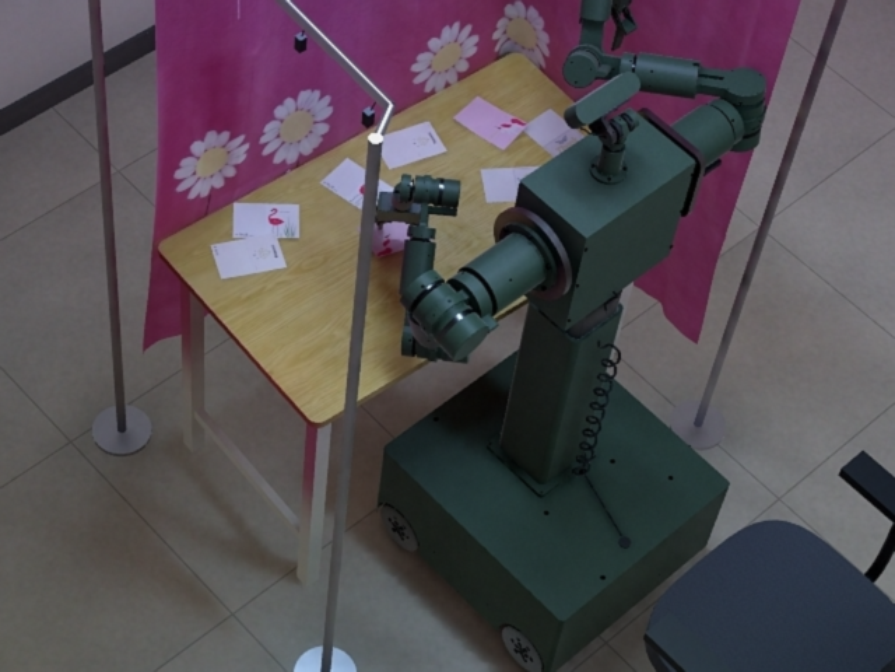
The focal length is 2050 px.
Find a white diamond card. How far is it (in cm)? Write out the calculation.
Position in the image: (245, 255)
Edge pixels: (215, 262), (280, 249)
Size in pixels = sqrt((280 - 215)^2 + (262 - 249)^2) = 66 px
Real size ≈ 14.1 cm
Distance from the camera = focal length * real size / size in pixels = 2050 * 14.1 / 66 = 438.0 cm
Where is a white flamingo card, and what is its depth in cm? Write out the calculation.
Position in the image: (287, 217)
Edge pixels: (233, 220), (298, 220)
Size in pixels = 298 - 233 = 65 px
Real size ≈ 13.7 cm
Distance from the camera = focal length * real size / size in pixels = 2050 * 13.7 / 65 = 432.1 cm
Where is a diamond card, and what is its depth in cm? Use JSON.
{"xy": [430, 143], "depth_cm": 451.4}
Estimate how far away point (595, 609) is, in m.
4.442
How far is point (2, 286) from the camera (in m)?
5.098
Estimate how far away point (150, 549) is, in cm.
469.4
